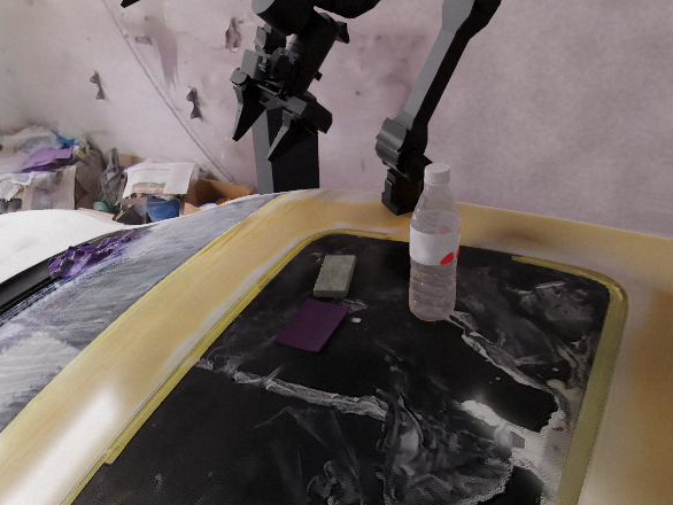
Could you tell me the width of the clear plastic bottle located at (425, 261), in m? Tell me briefly. Answer: Probably around 0.063 m.
Distance between the clear plastic bottle located at (425, 261) and the grey sanding block located at (337, 270) please
(Unit: m) Tell me briefly. Answer: Around 0.206 m, point to point.
how far apart the purple cloth located at (74, 265) and the purple sandpaper sheet located at (326, 317)
(Unit: m) Tell me briefly. Answer: 1.019 m
